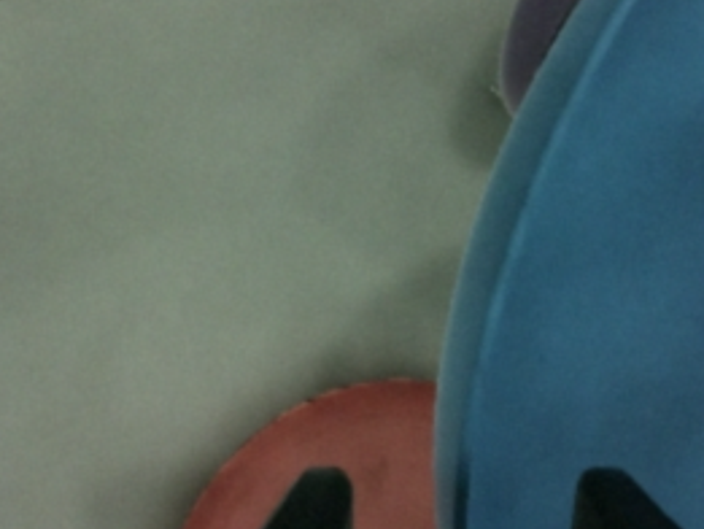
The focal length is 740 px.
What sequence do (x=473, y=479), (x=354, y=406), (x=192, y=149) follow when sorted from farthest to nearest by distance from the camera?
(x=192, y=149), (x=354, y=406), (x=473, y=479)

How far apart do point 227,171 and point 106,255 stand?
74 millimetres

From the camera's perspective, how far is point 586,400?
13.0 cm

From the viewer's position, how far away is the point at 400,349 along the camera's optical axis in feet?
1.233

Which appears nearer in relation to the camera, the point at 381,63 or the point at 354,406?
the point at 354,406

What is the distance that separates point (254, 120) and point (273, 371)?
0.138 metres

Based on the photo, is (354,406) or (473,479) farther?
(354,406)

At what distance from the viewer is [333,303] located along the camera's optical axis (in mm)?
381

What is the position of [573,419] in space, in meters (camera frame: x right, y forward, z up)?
(0.039, 0.130, -0.027)

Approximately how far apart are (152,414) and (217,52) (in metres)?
0.200

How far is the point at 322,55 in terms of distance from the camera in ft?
1.393

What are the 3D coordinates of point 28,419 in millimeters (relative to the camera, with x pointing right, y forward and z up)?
(-145, 354, -69)

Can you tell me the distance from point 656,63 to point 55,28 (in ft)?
1.258

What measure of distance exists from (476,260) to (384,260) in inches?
11.92

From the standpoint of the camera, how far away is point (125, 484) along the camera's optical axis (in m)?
0.349

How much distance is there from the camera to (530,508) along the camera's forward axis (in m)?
0.131

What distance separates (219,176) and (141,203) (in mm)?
42

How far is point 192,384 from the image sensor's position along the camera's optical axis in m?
0.364

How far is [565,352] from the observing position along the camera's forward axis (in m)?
0.124

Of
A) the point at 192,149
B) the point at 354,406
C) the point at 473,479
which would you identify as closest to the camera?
the point at 473,479

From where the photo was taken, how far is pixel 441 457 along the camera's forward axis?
0.093 meters

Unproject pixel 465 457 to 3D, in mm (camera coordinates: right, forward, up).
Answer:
(13, 85, -22)
